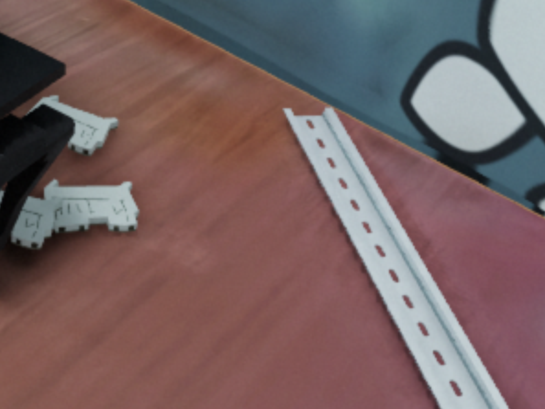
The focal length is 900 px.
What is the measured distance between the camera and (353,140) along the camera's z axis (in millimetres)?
592

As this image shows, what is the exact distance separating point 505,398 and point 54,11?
40.1 centimetres

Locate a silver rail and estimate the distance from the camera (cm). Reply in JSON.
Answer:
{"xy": [391, 237], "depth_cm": 52.4}

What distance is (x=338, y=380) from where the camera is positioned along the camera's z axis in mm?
438

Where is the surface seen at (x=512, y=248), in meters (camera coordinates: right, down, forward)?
(0.146, 0.027, 0.540)

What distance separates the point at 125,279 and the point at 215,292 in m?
0.05

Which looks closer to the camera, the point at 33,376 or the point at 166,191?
the point at 33,376

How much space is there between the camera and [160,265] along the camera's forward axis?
475 millimetres

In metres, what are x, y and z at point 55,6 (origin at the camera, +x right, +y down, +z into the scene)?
(-0.149, -0.137, 0.643)

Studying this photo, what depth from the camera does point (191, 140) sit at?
559mm

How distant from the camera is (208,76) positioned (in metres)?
0.62

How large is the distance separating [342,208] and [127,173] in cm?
12.5

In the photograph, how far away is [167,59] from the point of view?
0.62 meters

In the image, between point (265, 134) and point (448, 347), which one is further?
point (265, 134)

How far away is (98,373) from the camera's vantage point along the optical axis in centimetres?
41.6

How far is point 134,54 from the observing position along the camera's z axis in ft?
2.03

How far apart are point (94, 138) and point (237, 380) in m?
0.18

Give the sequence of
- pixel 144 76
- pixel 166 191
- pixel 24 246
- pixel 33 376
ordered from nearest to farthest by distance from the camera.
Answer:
1. pixel 33 376
2. pixel 24 246
3. pixel 166 191
4. pixel 144 76
